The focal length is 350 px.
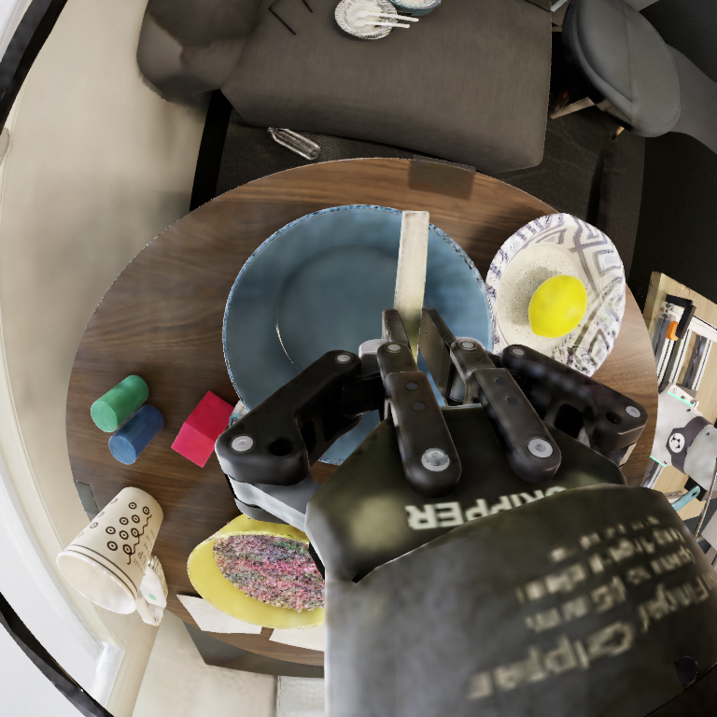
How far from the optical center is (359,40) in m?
0.69

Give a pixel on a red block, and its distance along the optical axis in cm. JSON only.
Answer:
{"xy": [202, 432], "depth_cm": 24.0}

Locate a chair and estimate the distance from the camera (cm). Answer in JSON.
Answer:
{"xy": [591, 39], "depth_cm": 67.1}

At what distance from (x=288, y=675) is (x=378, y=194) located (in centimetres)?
167.5

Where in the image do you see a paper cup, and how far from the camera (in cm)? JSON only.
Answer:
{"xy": [120, 529], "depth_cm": 25.8}

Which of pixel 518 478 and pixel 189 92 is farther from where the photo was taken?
pixel 189 92

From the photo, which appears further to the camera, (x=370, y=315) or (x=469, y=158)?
(x=469, y=158)

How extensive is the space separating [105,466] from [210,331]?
0.22 meters

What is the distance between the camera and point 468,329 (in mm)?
240

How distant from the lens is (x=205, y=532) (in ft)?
1.14

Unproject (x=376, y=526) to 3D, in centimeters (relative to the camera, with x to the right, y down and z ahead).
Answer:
(0.4, 3.3, 6.4)

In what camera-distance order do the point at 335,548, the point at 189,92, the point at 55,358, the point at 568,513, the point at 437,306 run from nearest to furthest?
the point at 568,513, the point at 335,548, the point at 437,306, the point at 55,358, the point at 189,92

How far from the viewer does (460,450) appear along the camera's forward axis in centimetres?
8.2

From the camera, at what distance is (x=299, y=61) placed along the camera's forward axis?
2.294 ft

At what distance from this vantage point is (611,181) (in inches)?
48.22

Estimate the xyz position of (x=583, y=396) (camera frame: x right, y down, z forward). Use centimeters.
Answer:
(7.2, 1.2, 9.8)

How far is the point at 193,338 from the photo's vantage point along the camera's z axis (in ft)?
0.91

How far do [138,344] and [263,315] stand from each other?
130mm

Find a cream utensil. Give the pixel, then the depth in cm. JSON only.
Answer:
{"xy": [415, 265], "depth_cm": 14.6}

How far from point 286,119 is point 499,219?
0.99m

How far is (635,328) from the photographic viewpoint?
29.8cm

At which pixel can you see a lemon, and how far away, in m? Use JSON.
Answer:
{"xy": [569, 292], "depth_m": 0.236}
